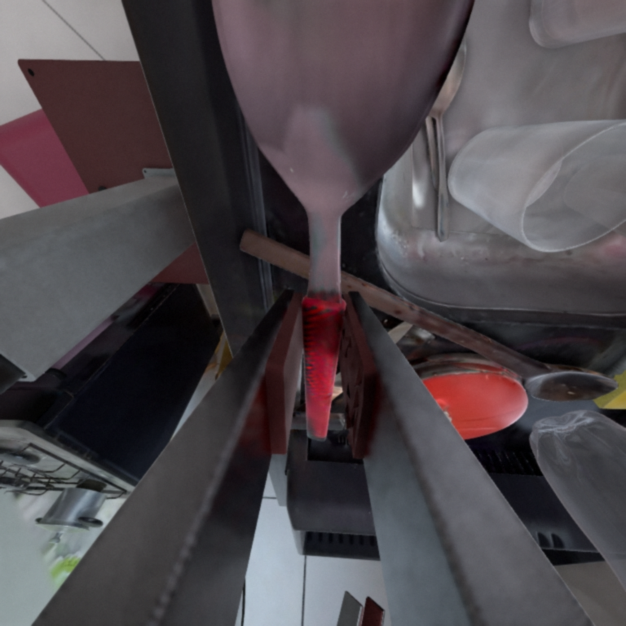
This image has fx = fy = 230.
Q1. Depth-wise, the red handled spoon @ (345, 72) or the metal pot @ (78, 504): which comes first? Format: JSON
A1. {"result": "red handled spoon"}

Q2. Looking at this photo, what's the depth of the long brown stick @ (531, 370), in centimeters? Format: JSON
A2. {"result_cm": 21.2}

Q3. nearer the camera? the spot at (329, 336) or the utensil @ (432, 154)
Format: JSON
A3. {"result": "spot at (329, 336)"}

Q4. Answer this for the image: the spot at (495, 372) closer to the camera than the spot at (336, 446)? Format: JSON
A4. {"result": true}

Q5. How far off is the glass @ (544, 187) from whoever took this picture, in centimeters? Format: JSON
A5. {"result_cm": 18.9}

